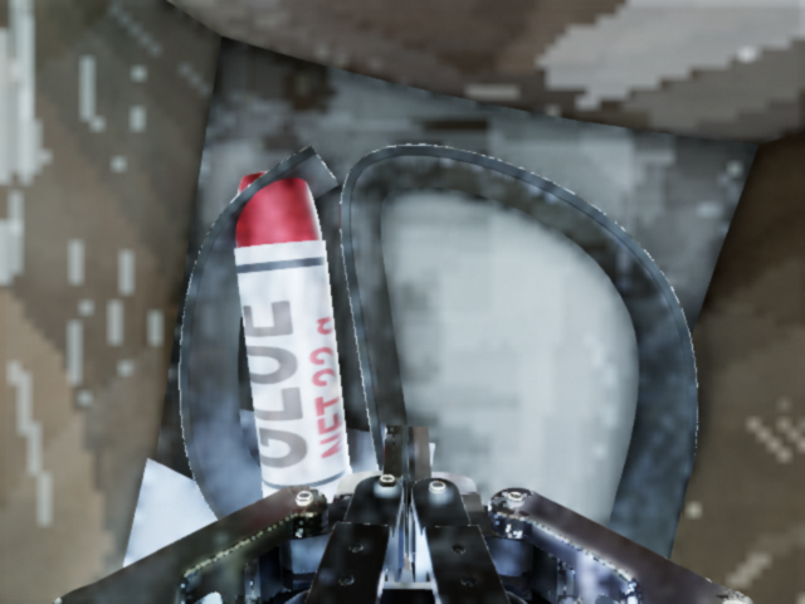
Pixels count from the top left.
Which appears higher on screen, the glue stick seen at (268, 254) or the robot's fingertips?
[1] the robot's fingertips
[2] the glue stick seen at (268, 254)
[2] the glue stick seen at (268, 254)

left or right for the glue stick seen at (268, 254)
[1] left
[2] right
[1] left

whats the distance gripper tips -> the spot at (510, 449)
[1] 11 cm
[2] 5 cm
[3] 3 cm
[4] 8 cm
[4] 8 cm

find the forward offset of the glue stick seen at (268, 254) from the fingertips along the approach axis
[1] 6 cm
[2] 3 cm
[2] 3 cm

